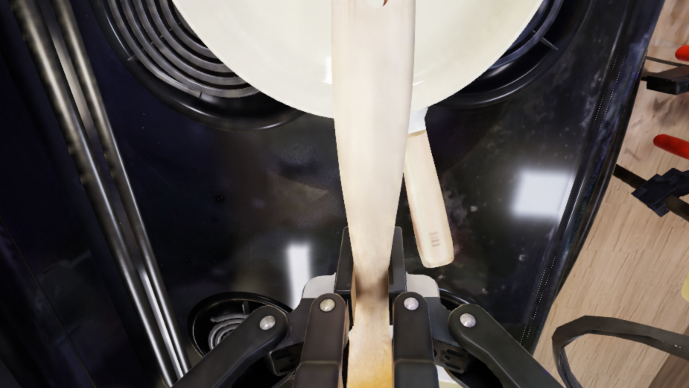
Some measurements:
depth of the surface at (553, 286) 0.371 meters.
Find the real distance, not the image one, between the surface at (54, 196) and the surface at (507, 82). 0.500 meters.
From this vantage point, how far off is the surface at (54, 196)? 0.393 meters.
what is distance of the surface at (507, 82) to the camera 0.277 meters.
